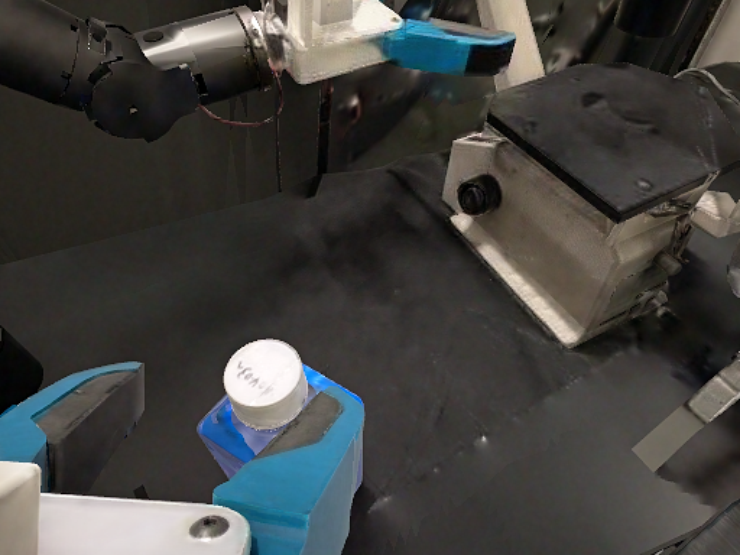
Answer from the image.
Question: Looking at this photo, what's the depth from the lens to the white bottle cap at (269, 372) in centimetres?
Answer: approx. 22.5 centimeters

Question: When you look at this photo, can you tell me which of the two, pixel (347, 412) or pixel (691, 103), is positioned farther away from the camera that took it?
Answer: pixel (691, 103)

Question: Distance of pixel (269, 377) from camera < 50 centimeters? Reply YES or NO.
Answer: YES

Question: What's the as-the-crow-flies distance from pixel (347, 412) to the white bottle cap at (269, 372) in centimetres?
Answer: approx. 7.8 centimeters

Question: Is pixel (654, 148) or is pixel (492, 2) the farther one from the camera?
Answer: pixel (492, 2)

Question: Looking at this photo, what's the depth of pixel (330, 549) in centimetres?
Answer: approx. 11.6 centimeters

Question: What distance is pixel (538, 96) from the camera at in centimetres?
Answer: approx. 43.4 centimeters

